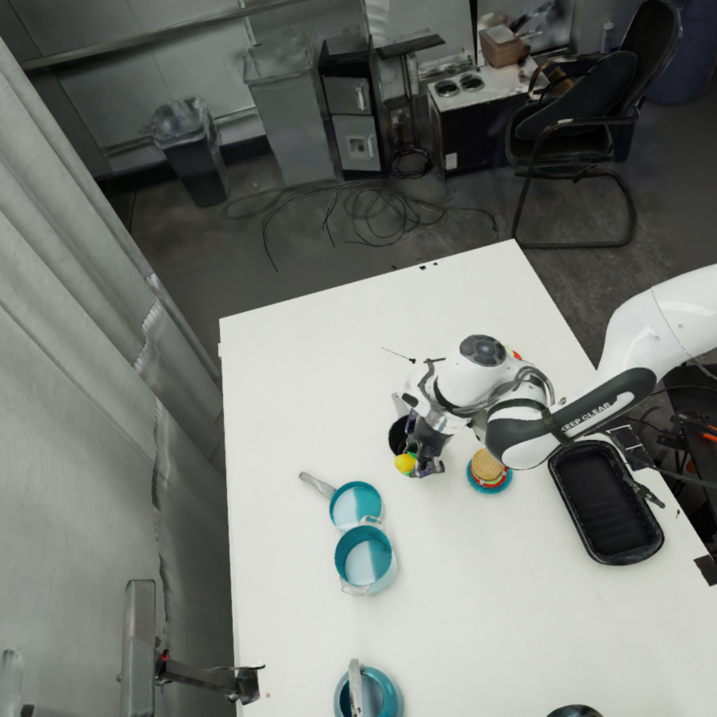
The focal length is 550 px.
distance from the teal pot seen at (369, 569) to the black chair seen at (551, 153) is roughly 1.97 m
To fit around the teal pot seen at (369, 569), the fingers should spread 0.12 m.
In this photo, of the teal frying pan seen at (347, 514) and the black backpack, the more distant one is the black backpack.
